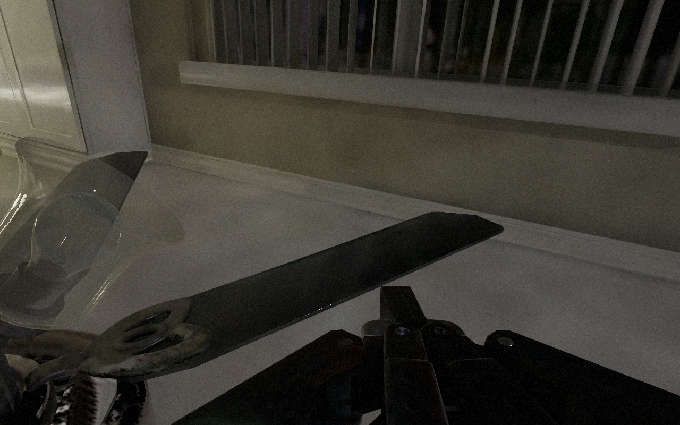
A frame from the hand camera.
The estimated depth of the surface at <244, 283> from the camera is 45.8 cm.
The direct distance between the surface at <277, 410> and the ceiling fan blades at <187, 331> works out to 30.8 cm.
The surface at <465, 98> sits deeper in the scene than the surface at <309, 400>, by 98.6 cm.
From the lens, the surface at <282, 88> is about 134.0 cm away.
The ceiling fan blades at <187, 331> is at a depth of 35.5 cm.
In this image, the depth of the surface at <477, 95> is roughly 106.5 cm.
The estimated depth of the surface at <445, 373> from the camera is 9.8 cm.
